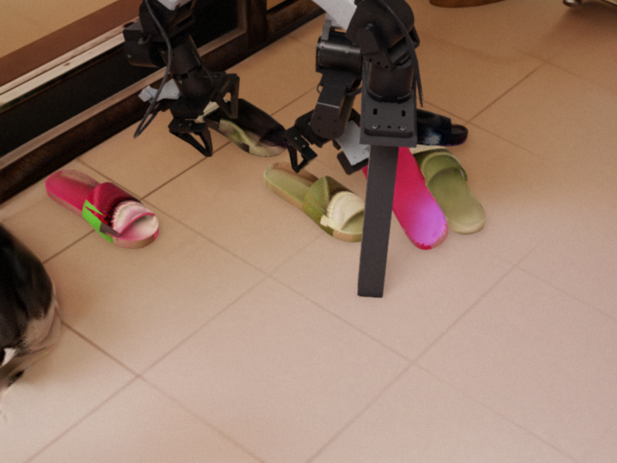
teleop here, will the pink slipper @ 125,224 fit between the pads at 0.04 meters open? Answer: Nope.
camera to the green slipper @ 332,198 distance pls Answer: The green slipper @ 332,198 sits about 2.10 meters away.
